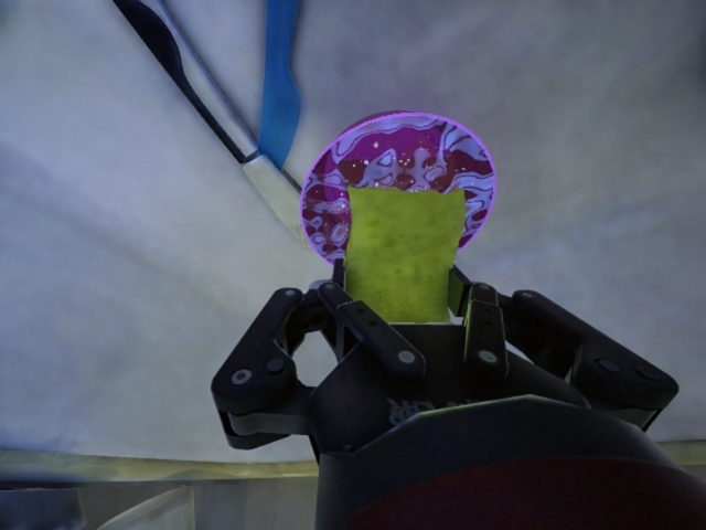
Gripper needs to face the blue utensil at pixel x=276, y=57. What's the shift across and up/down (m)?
0.066 m left, 0.120 m up

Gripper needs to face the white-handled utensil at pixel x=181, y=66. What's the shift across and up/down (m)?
0.116 m left, 0.116 m up

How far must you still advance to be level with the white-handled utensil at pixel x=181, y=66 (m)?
0.006 m

